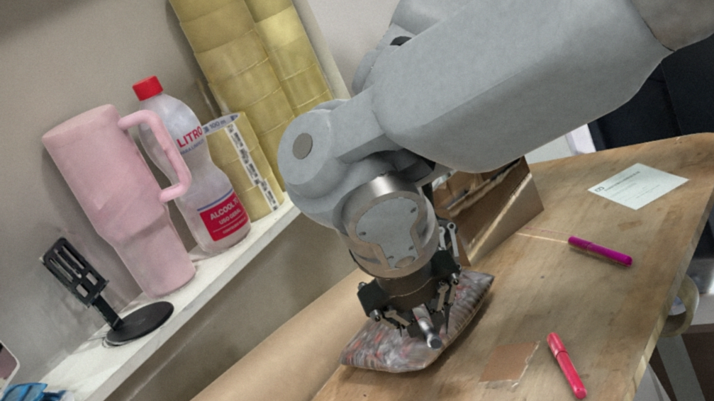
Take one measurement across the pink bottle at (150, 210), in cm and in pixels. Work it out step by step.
Actual size ≈ 22.2 cm
Edges: (101, 129), (191, 279)
Apparent size = sqrt((191 - 101)^2 + (279 - 129)^2) = 175 px
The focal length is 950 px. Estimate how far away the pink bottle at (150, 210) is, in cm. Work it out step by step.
Distance = focal length * actual size / apparent size = 950 * 22.2 / 175 = 120.5 cm
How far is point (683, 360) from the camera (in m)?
1.818
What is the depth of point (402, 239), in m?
0.687
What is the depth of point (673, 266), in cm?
122.8
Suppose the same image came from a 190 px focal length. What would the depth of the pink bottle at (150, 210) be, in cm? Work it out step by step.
Distance = focal length * actual size / apparent size = 190 * 22.2 / 175 = 24.1 cm
